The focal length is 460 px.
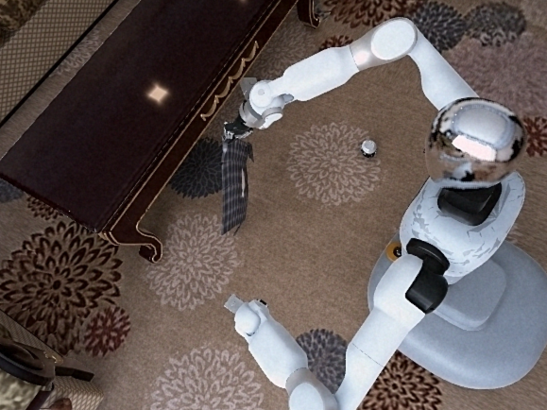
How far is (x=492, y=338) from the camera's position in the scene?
138.3cm

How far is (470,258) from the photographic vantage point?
974mm

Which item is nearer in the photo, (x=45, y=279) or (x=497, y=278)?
(x=497, y=278)

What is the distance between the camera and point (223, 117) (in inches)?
87.52

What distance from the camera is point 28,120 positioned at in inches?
94.74

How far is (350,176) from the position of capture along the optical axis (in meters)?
1.984

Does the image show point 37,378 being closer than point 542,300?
Yes

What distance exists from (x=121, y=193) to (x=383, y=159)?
1.095 metres

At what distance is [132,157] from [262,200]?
0.603 meters

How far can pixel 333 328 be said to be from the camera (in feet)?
5.646

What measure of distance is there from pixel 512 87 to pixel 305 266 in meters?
1.241

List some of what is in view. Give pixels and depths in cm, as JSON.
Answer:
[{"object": "coffee table", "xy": [209, 44], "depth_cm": 179.8}]

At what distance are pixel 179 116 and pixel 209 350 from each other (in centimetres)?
88.7

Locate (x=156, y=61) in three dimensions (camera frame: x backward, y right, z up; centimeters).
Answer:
(-180.1, -46.0, 56.2)

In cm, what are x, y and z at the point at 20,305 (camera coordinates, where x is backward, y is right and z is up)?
(-195.6, -107.3, -42.6)

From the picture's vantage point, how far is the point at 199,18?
73.62 inches

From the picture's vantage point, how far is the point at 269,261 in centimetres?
187.3

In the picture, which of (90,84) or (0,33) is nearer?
(90,84)
